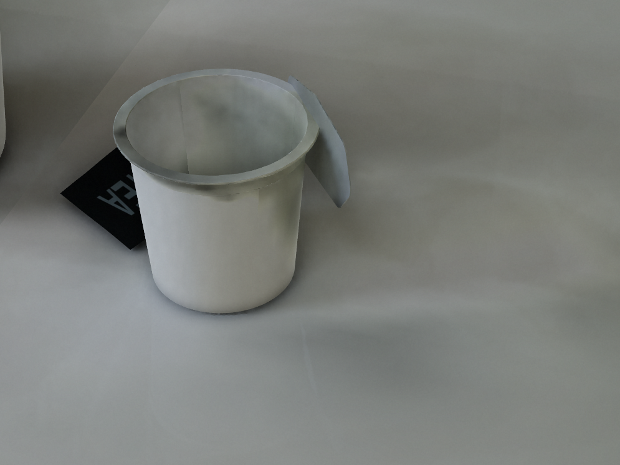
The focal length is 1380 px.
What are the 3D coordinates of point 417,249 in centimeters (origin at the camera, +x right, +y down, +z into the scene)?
(2.9, 0.5, 37.0)

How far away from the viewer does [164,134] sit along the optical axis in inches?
13.97

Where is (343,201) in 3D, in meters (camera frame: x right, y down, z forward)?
(0.008, -0.007, 0.327)

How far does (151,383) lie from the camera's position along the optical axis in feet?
1.081

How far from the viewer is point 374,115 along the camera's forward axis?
421 mm

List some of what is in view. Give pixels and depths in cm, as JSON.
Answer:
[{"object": "small white cup", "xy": [234, 169], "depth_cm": 36.7}]

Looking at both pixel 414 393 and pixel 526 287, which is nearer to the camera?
pixel 414 393

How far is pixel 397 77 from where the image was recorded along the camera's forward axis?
1.439 feet

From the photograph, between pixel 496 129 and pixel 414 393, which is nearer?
pixel 414 393

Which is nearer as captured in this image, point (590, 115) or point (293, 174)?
point (293, 174)

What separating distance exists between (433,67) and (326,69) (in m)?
0.034

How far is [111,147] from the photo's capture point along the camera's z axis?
0.408 metres

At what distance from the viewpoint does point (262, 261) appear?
0.341m

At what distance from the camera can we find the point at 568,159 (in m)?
0.403

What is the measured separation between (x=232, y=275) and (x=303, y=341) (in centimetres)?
2.4

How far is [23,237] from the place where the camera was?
37.4 centimetres

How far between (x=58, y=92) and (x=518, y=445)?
0.641 feet

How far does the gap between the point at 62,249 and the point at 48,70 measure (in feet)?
0.305
